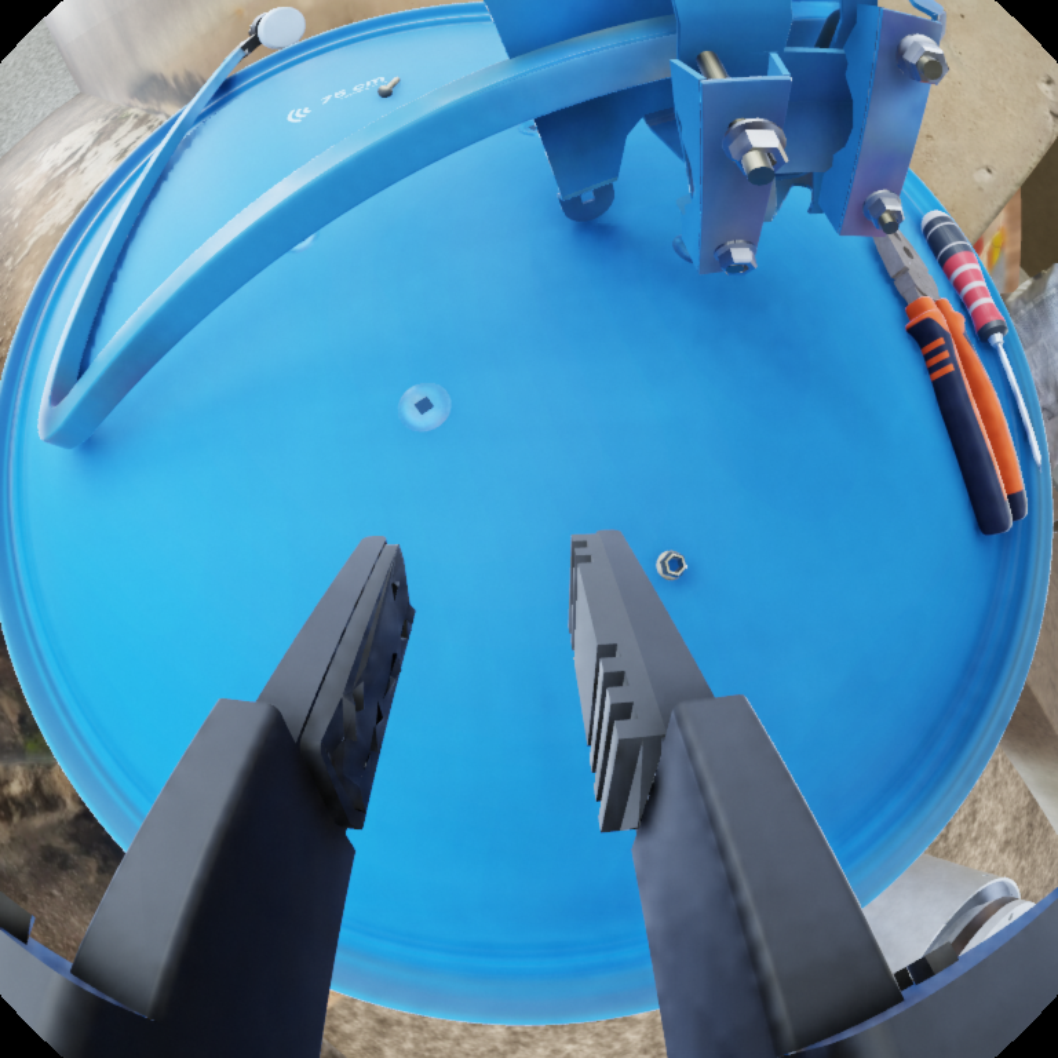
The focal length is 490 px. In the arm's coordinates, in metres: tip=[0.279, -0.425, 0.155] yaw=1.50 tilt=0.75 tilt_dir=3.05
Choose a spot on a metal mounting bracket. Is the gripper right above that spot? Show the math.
Metal mounting bracket: at (807, 113)
Spot straight below the gripper: (502, 631)
Error right in the image ≈ 0.081 m
Error up in the image ≈ 0.112 m
Image right, in the arm's axes = (cos(yaw), sin(yaw)) = (cos(1.50), sin(1.50)) = (0.071, 0.997)
Image up, in the arm's axes = (-sin(yaw), cos(yaw)) = (-0.997, 0.071)
Move = error right × image right + error up × image up = 0.081 × (0.071, 0.997) + 0.112 × (-0.997, 0.071) = (-0.106, 0.089) m
Goal = tip + move = (0.279, -0.425) + (-0.106, 0.089) = (0.173, -0.336) m
Length of the move = √((-0.106)² + 0.089²) = 0.138 m
Lined up (within 0.02 m)? 0.138 ≥ 0.02, so no
